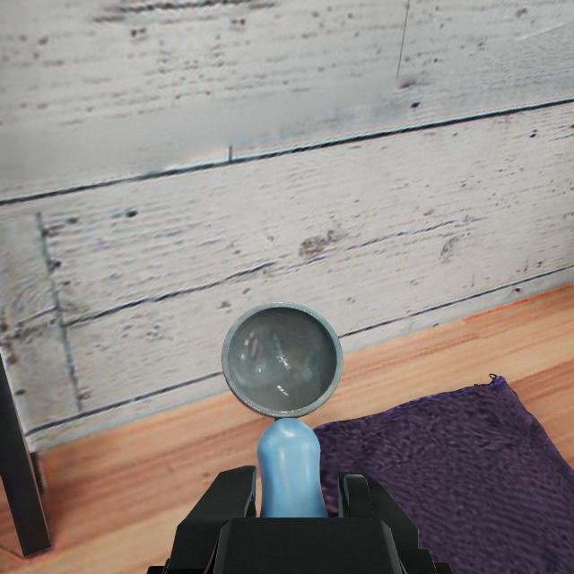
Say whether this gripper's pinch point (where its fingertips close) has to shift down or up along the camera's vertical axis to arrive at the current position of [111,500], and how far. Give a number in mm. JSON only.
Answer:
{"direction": "down", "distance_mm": 24}

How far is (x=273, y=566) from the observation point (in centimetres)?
9.4

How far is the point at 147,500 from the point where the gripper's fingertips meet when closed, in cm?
10.4

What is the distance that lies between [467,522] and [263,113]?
16.8cm

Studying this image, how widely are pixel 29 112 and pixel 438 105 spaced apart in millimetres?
155

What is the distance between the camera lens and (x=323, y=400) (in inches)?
7.42

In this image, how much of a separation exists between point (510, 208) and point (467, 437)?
0.118m

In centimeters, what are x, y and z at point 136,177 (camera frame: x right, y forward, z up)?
(-5.1, 21.9, 3.8)

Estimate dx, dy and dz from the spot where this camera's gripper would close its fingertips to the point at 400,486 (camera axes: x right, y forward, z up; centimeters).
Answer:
(4.2, 7.3, -1.6)

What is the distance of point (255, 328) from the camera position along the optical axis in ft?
0.674

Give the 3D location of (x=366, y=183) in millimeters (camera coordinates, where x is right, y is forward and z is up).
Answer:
(33, 266, 43)

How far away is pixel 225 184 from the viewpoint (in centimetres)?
23.6

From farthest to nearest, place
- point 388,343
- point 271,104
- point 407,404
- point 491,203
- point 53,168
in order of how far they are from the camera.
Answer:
point 388,343
point 491,203
point 407,404
point 271,104
point 53,168

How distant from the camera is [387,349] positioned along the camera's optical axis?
1.092 feet

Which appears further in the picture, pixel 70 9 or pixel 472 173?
pixel 472 173

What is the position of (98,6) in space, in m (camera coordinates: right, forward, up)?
(-0.054, 0.183, 0.080)

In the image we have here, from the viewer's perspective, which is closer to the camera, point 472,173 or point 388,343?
point 472,173

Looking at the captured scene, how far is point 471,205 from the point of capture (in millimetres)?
304

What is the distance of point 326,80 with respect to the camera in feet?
0.752

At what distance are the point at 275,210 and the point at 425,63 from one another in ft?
0.262

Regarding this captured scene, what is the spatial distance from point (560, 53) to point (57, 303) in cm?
22.8

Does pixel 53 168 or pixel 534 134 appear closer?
pixel 53 168

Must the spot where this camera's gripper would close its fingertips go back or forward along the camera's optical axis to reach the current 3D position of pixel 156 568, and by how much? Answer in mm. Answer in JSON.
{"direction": "back", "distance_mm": 36}

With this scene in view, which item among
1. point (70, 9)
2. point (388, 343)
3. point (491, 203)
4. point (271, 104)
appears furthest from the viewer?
point (388, 343)

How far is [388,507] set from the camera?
15.6 centimetres

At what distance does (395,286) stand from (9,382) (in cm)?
17.8

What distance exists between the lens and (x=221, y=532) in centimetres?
10.5
